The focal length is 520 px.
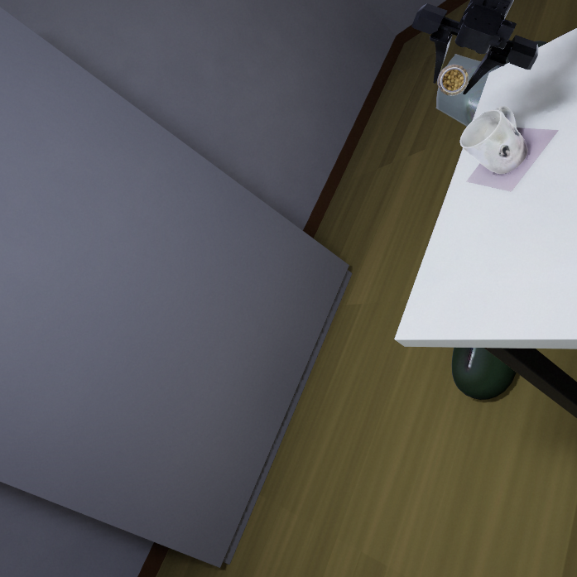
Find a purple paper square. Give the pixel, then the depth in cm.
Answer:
(488, 177), 88.9 cm

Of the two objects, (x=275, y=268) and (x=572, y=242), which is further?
(x=275, y=268)

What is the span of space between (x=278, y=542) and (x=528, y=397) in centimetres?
105.9

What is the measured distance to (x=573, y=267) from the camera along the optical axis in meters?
0.665

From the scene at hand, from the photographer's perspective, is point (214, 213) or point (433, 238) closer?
point (433, 238)

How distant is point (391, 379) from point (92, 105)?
60.28 inches

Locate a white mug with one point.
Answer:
(497,153)

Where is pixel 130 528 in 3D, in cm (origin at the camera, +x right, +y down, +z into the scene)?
(-57.4, 86.2, 191.9)

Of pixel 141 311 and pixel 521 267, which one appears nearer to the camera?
pixel 521 267

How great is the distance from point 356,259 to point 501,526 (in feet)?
4.787

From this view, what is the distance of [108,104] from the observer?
1976 mm

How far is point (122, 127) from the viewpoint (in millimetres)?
1997

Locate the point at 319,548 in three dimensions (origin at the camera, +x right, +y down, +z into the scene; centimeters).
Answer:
(9.9, 86.1, 179.3)

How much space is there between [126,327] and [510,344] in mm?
1551

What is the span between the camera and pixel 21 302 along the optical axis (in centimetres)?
177.5

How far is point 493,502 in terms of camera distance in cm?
139.8

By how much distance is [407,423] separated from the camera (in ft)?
5.811

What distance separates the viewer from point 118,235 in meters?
1.964

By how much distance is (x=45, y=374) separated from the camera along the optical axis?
70.91 inches
